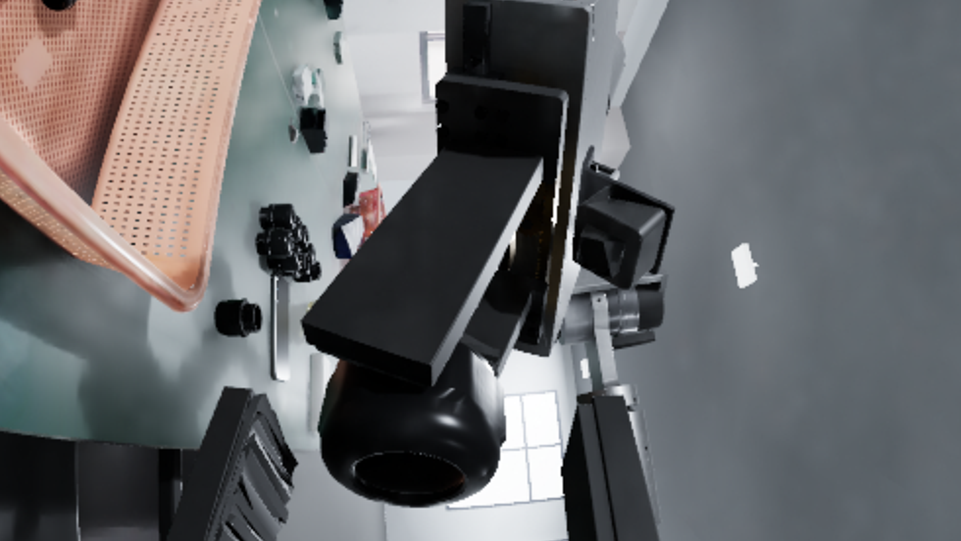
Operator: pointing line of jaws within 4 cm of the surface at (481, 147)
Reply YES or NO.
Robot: YES
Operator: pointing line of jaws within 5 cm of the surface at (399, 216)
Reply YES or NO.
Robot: YES
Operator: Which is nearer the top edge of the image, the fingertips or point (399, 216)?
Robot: Point (399, 216)
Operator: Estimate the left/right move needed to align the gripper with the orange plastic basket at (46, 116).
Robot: Left 25.6 cm
